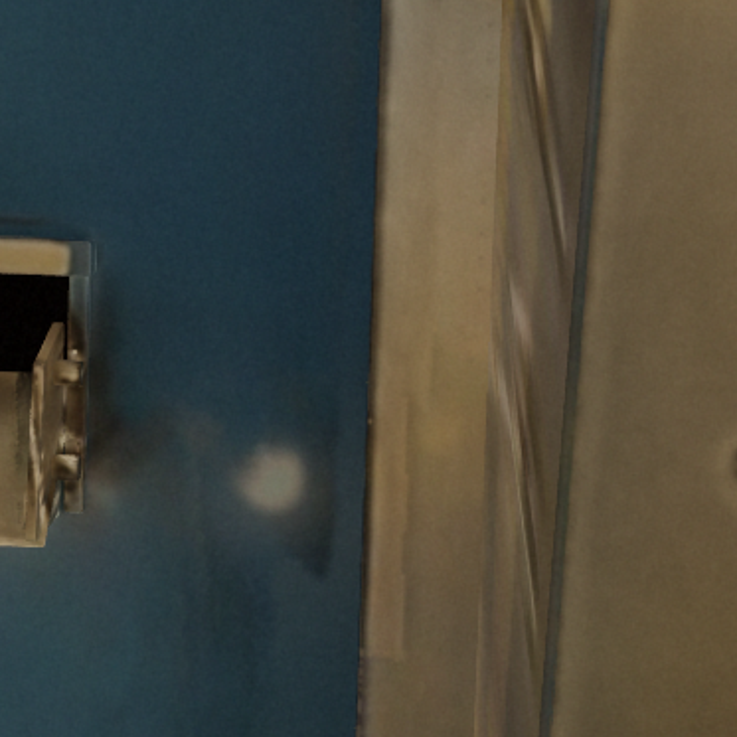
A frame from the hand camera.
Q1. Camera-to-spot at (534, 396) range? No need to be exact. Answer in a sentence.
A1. It's roughly 22 centimeters from the lens.

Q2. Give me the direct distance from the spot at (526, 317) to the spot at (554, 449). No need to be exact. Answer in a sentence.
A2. It comes to 4 centimeters.

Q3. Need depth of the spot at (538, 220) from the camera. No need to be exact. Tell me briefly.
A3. About 22 centimeters from the camera.

